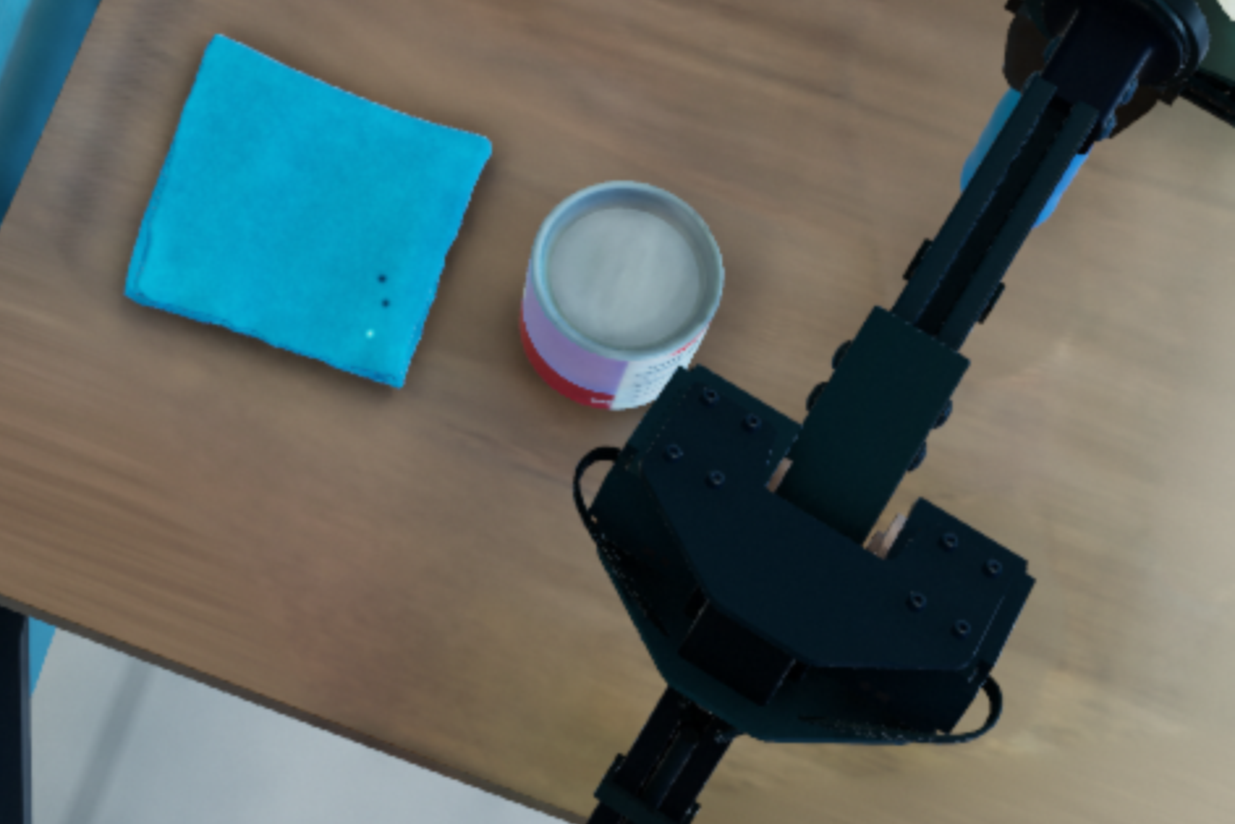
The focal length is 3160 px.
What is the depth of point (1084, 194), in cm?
115.6
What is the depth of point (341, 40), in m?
1.179
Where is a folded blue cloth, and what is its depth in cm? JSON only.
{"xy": [312, 200], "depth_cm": 113.9}
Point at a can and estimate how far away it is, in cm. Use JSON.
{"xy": [613, 273], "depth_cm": 108.8}
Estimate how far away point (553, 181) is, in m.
1.155
